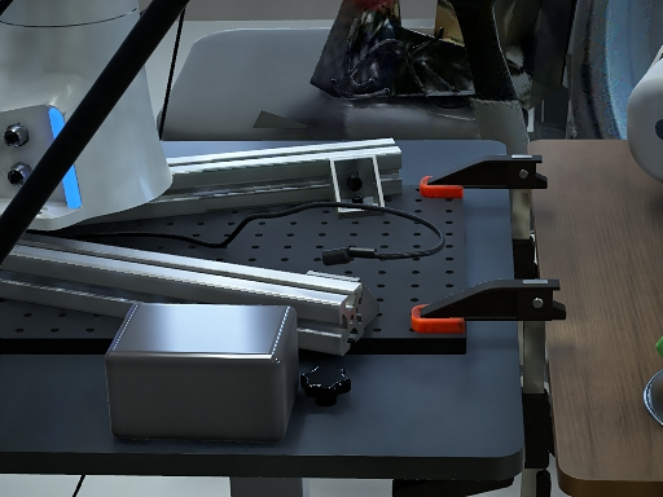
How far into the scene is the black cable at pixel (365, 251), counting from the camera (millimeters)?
1030 millimeters or so.
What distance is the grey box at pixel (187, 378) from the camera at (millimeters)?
1008 millimeters.
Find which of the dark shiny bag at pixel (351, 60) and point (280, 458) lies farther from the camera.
My answer is the dark shiny bag at pixel (351, 60).
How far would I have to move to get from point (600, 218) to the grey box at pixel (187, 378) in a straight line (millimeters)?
The distance is about 490 millimeters.
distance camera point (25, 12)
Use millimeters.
1163 millimeters or so.
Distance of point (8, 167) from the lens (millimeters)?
Depth: 1201 millimeters.
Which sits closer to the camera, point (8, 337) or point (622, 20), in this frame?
The nearer one is point (8, 337).
